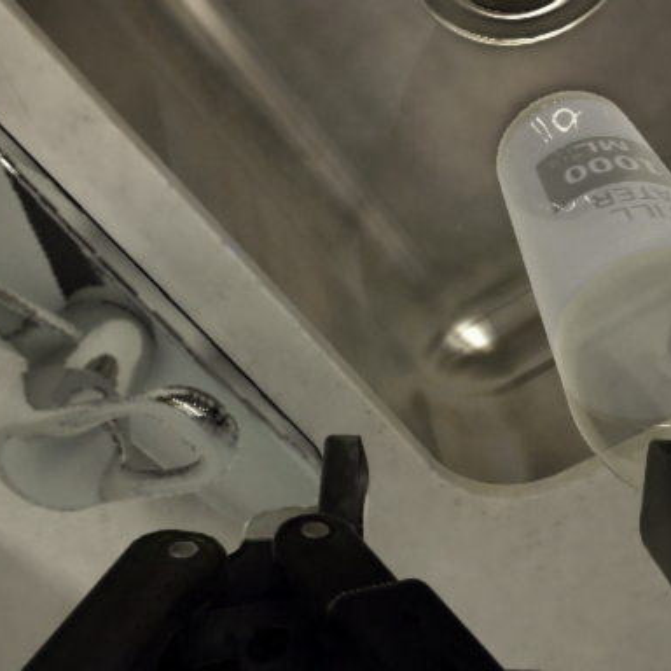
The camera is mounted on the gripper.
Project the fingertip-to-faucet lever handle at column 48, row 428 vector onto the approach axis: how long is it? 6.2cm
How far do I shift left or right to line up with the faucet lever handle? left: 11.4cm
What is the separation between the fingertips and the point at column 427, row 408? 29.5cm
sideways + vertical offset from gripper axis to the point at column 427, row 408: right: 1.4cm, then down: 9.3cm
